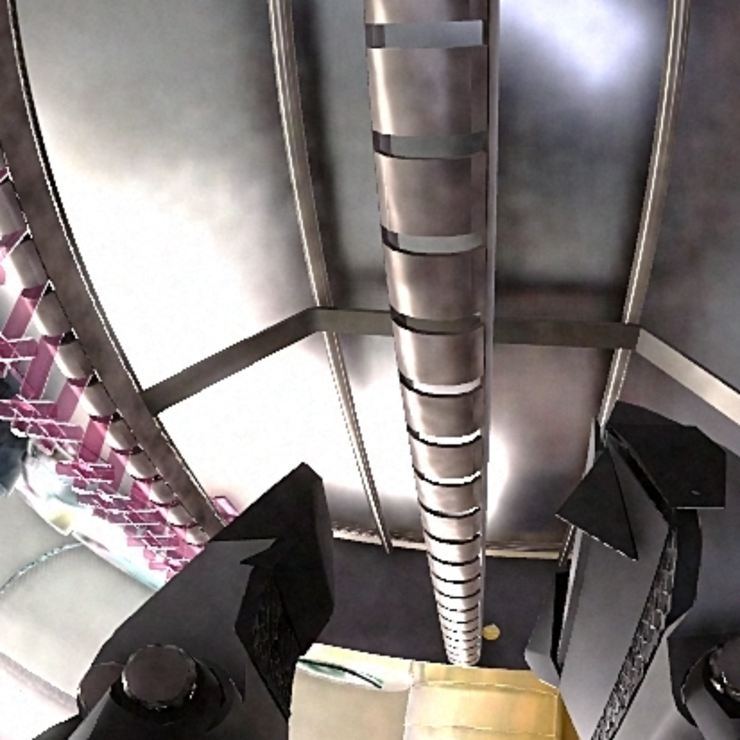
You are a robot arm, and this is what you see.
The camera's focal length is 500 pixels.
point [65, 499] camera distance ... 29.5 centimetres
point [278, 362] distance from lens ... 17.8 centimetres
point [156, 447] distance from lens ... 12.7 centimetres
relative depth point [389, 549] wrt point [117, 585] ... -14.8 centimetres
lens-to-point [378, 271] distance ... 14.0 centimetres
